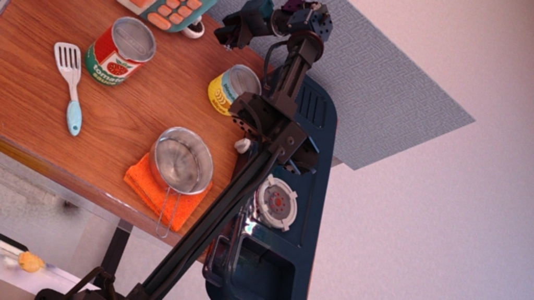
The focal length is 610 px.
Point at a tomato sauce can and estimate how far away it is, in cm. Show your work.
Position in the image: (102, 58)
Edge pixels: (94, 78), (147, 26)
Size in pixels = sqrt((147 - 94)^2 + (78 - 26)^2) = 74 px
Actual size: about 10.2 cm
Distance from the camera = focal length * actual size / size in pixels = 610 * 10.2 / 74 = 84.1 cm
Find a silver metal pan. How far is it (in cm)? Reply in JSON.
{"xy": [184, 174], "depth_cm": 88.0}
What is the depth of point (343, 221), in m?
2.23
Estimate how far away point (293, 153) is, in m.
0.65
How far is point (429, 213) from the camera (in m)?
2.62
